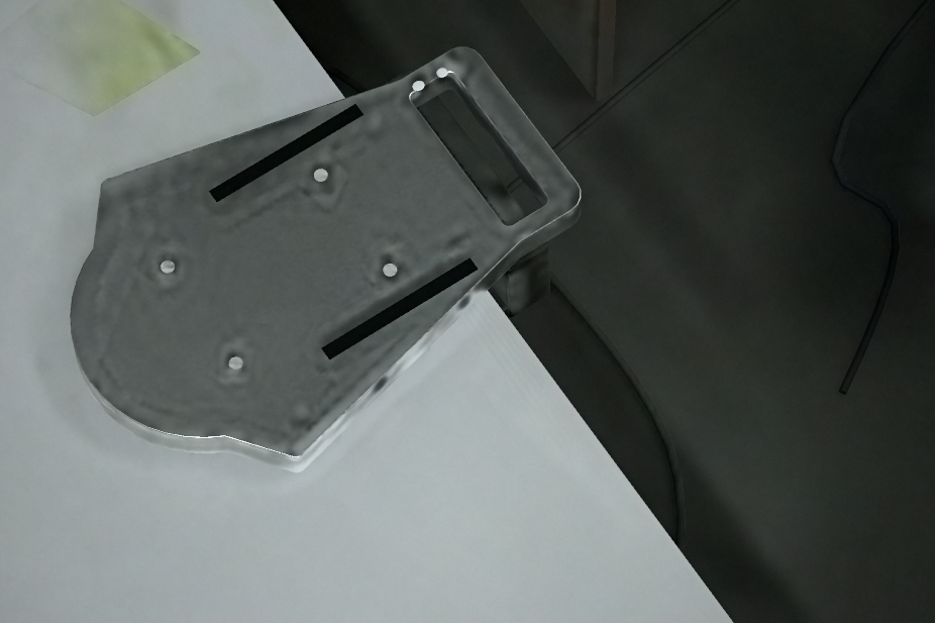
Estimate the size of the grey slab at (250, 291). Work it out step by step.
Physical size: about 28.4 cm
Opposite edges: (97, 401), (515, 101)
Size in the image = sqrt((515 - 97)^2 + (401 - 101)^2) = 515 px
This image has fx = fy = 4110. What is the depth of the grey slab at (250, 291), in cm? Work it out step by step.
Distance = focal length * physical size / size in the image = 4110 * 28.4 / 515 = 226.6 cm
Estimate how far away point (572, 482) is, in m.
2.172
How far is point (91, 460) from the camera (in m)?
2.183
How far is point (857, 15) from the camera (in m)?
3.126
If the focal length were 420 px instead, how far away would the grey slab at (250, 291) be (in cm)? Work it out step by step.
Distance = focal length * physical size / size in the image = 420 * 28.4 / 515 = 23.2 cm
